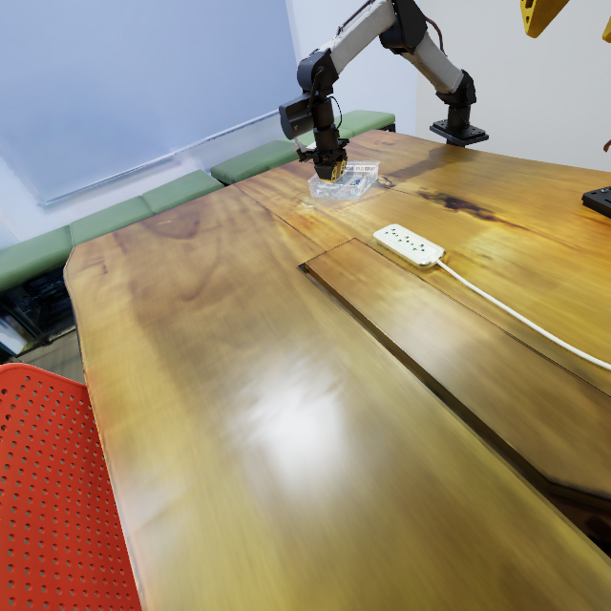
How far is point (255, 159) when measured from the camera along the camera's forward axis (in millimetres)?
2146

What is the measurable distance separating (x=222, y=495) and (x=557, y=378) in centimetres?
40.7

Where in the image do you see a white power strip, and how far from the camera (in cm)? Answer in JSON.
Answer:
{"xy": [425, 250], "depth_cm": 57.4}

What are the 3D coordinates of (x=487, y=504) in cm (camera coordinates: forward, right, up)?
(30.4, 17.2, -18.8)

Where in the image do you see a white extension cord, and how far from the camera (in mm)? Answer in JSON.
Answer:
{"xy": [441, 264], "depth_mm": 551}

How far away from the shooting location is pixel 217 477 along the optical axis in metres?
0.373

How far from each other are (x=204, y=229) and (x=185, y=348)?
43.1 centimetres

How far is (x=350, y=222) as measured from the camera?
0.737m

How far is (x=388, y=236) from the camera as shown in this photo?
2.071ft

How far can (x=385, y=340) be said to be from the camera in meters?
0.487

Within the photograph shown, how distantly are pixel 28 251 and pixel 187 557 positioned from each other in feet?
6.839

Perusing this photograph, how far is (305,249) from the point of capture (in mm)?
693

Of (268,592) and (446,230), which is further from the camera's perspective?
(446,230)

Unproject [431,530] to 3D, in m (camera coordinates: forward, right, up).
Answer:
(0.298, 0.116, -0.208)

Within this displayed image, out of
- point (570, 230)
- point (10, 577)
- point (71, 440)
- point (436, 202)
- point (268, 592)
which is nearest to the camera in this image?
point (268, 592)

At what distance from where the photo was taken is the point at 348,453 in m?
0.363

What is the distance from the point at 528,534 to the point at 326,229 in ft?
1.992

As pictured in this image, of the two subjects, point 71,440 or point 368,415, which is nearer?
point 368,415

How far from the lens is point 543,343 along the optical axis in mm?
416
